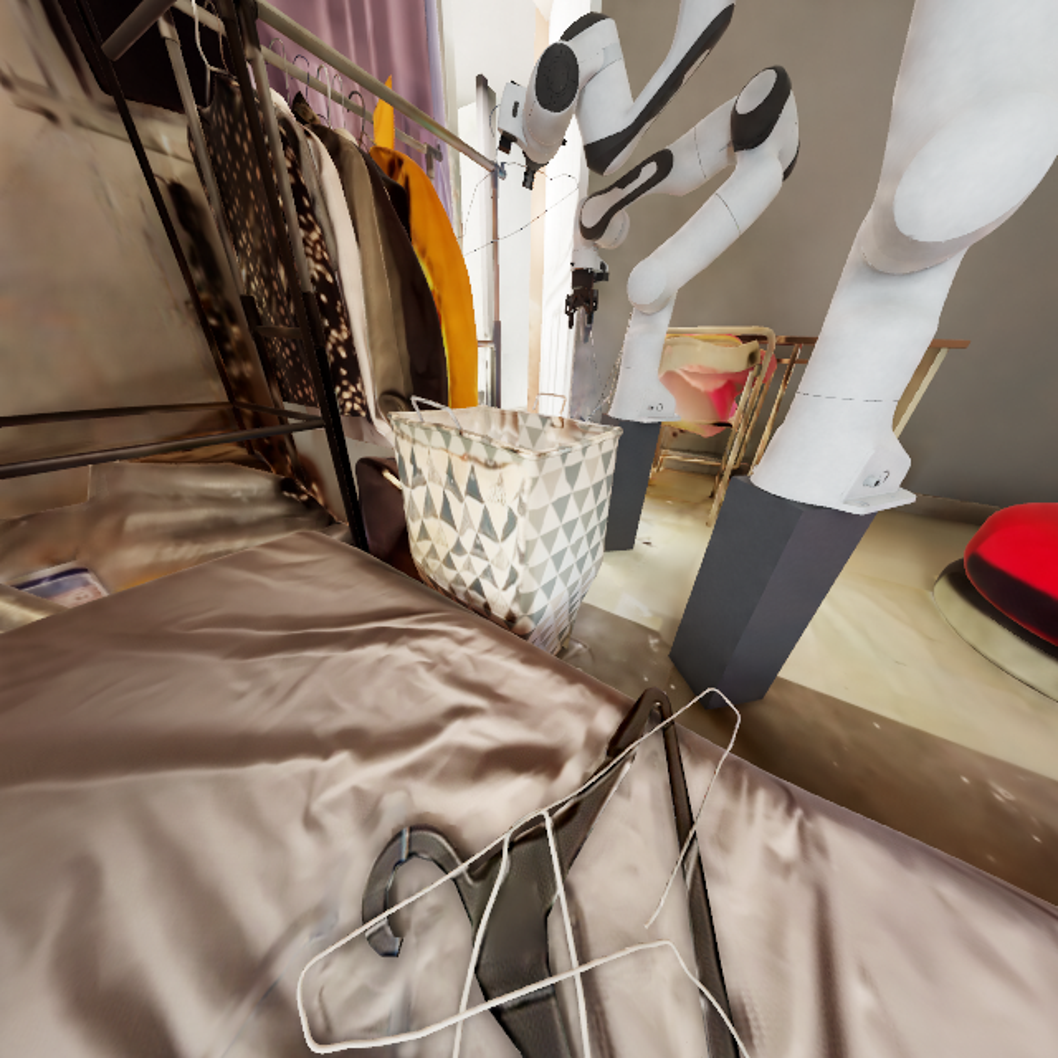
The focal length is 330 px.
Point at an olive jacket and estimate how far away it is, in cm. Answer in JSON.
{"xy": [356, 182], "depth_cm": 65.1}
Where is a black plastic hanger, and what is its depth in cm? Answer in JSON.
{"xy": [514, 911], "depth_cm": 22.1}
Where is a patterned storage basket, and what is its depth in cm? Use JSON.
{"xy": [528, 505], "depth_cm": 43.6}
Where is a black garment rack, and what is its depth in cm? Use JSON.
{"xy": [133, 30], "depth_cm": 51.6}
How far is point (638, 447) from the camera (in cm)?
103.3
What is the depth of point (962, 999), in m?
0.198
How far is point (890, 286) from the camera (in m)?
0.408
